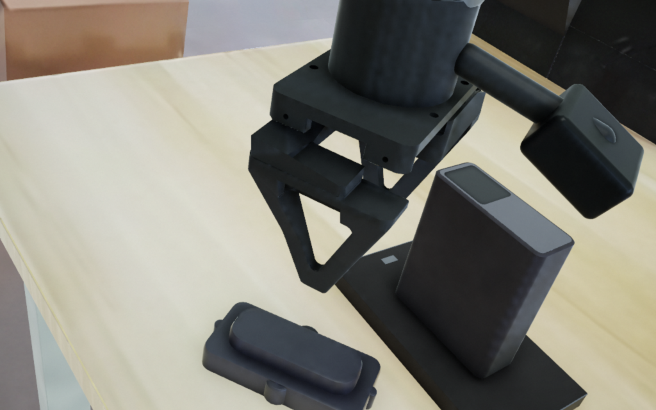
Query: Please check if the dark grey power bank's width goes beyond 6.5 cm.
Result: yes
